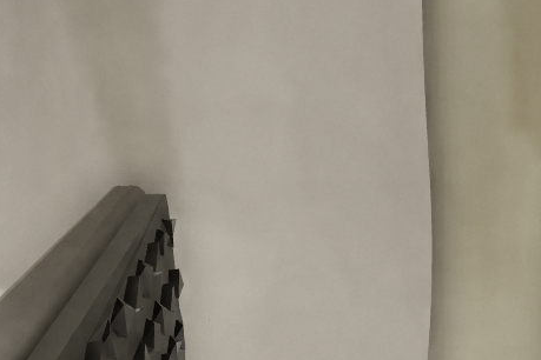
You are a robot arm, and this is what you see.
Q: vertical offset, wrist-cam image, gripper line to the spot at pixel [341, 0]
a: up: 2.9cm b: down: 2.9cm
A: a
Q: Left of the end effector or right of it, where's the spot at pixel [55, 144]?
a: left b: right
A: a
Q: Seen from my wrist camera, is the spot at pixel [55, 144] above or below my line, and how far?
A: Up: 1.3cm.
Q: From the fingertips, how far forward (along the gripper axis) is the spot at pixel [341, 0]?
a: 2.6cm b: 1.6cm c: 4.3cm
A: b
